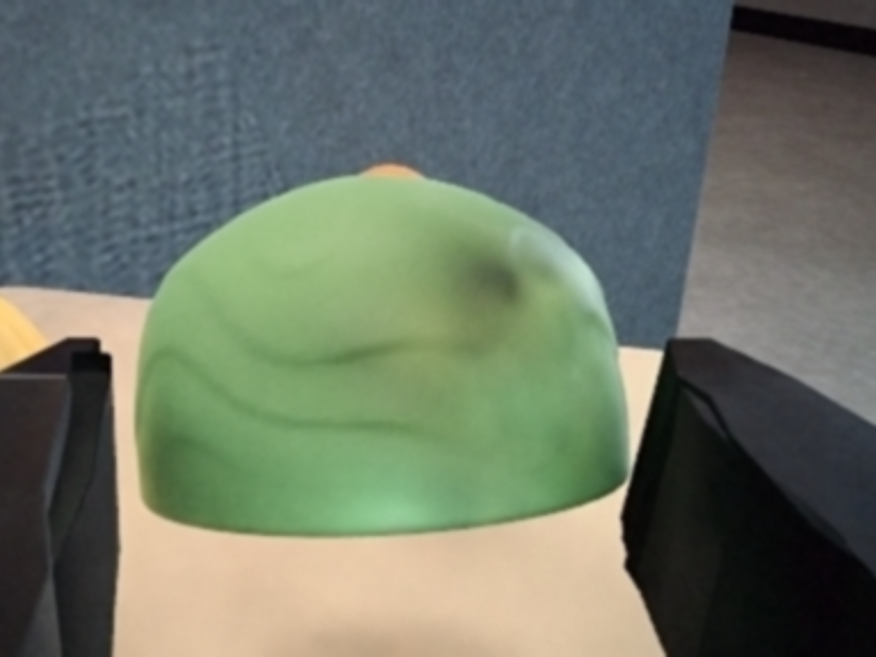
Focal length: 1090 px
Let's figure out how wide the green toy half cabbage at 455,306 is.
~4.5 cm
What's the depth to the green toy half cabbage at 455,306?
~9.2 cm
